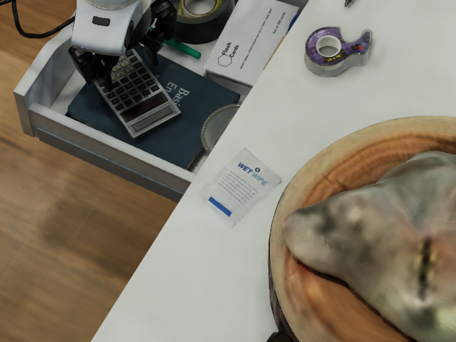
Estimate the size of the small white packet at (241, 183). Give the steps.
True span ≈ 8.0 cm
Opposite edges: (214, 210), (263, 163)
Apparent span = √((263 − 214)² + (210 − 163)²) = 68 px
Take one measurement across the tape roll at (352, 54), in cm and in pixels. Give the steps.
True span ≈ 7.5 cm
Opposite edges: (305, 51), (370, 51)
Apparent span = 370 − 305 = 65 px
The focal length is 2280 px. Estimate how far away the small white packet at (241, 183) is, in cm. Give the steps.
Distance from the camera = focal length × true span / apparent span = 2280 × 8.0 / 68 = 268.2 cm
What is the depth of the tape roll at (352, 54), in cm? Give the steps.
Distance from the camera = focal length × true span / apparent span = 2280 × 7.5 / 65 = 263.1 cm
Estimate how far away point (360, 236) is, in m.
2.368
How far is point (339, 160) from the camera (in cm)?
247.5
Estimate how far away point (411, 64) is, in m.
2.610
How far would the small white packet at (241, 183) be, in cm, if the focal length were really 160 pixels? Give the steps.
Distance from the camera = focal length × true span / apparent span = 160 × 8.0 / 68 = 18.8 cm
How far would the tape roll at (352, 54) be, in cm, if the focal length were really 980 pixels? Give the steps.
Distance from the camera = focal length × true span / apparent span = 980 × 7.5 / 65 = 113.1 cm
